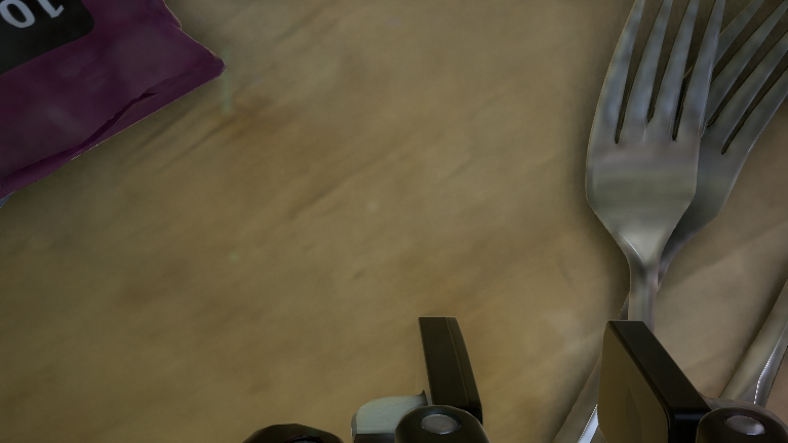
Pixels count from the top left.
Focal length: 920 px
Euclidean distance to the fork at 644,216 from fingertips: 6.6 cm
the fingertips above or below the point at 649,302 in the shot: below
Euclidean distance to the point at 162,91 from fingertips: 9.1 cm
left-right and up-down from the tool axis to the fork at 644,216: 3.7 cm right, 1.2 cm up
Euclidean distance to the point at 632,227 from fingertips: 6.4 cm
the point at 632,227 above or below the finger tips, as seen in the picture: above
